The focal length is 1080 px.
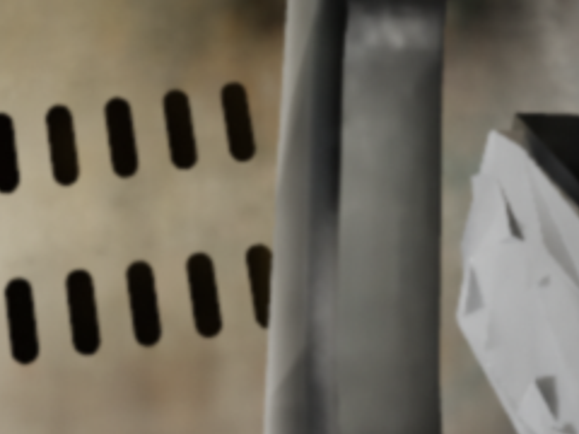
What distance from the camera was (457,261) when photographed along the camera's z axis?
33.0 centimetres

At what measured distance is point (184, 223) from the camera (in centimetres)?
31.8

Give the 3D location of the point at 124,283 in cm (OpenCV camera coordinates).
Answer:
(-4.8, 1.9, 31.3)

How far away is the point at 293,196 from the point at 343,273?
0.015 m

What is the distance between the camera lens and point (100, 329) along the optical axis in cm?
31.0

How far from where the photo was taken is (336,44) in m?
0.119

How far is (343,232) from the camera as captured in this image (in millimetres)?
117

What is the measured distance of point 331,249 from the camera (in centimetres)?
11.7

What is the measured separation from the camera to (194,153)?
337 mm

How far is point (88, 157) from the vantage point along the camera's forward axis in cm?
31.6

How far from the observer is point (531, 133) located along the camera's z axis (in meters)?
0.072

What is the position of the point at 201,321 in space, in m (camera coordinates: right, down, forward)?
(-0.027, 0.032, 0.330)

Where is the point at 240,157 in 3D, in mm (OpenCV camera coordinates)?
(-16, -18, 339)
